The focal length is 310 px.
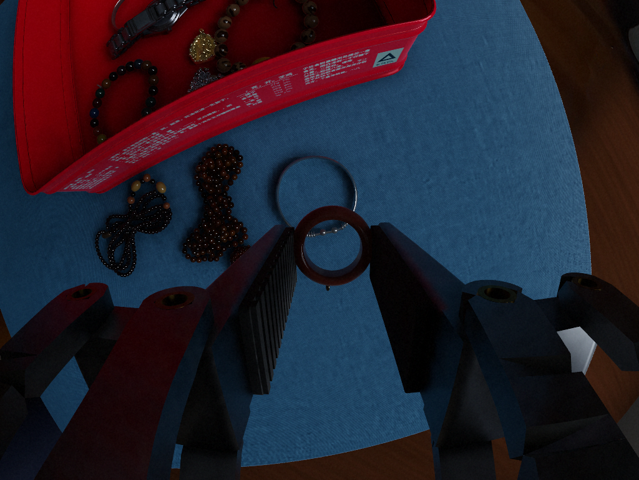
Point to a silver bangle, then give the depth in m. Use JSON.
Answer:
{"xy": [276, 195], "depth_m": 0.189}

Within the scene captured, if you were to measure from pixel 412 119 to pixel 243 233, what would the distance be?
0.133 meters

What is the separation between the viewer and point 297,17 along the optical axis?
6.92 inches

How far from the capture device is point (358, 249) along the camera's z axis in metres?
0.198

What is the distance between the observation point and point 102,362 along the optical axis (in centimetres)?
3.8

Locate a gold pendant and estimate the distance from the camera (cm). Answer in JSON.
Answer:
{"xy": [202, 49], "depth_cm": 17.4}

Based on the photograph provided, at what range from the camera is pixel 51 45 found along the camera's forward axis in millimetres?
152

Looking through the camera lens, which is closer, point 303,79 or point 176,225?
point 303,79

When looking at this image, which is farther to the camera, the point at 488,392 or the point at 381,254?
the point at 381,254

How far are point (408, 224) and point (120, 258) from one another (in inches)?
8.23

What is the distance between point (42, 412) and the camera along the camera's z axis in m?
0.300

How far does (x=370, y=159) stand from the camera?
0.190 metres

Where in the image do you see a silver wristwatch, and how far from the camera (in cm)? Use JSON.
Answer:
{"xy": [151, 18], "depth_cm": 16.0}

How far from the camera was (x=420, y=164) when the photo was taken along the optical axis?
0.190 m

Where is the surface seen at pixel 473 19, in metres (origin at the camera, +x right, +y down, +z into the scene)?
(0.115, -0.166, 0.173)

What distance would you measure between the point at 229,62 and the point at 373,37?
0.326 ft

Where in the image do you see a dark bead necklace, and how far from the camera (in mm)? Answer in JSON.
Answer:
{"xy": [136, 186], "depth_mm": 188}

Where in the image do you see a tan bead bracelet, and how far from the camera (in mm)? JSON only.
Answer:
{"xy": [221, 64], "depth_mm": 171}

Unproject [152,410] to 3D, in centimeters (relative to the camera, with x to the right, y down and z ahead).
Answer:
(-1.3, 1.4, 2.0)

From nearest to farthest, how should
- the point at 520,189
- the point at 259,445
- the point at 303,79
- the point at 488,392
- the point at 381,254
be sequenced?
1. the point at 488,392
2. the point at 381,254
3. the point at 303,79
4. the point at 520,189
5. the point at 259,445

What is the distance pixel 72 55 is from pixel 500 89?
352 mm

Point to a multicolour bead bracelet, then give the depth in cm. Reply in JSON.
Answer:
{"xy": [123, 69], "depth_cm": 17.4}

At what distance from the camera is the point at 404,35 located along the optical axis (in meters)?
0.126
